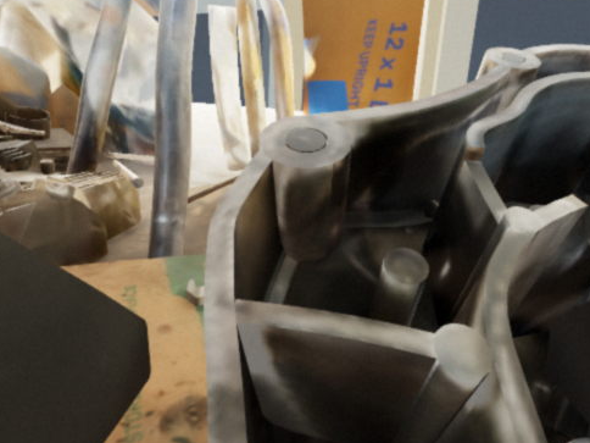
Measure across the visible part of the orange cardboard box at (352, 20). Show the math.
Real size ~ 27.7 cm
Opposite edges: (303, 22), (427, 19)
Apparent size = sqrt((427 - 303)**2 + (22 - 19)**2) = 124 px
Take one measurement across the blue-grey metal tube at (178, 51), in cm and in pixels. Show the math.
Real size ~ 4.3 cm
Opposite edges: (156, 51), (192, 52)
Apparent size = sqrt((192 - 156)**2 + (52 - 51)**2) = 36 px
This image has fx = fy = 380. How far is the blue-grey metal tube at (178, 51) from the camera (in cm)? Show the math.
Distance from the camera = focal length * real size / apparent size = 380 * 4.3 / 36 = 45.4 cm
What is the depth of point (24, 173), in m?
0.549
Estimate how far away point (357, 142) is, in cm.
12.1
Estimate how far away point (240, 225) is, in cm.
8.6
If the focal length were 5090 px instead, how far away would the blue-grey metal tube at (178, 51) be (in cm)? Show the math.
Distance from the camera = focal length * real size / apparent size = 5090 * 4.3 / 36 = 608.0 cm
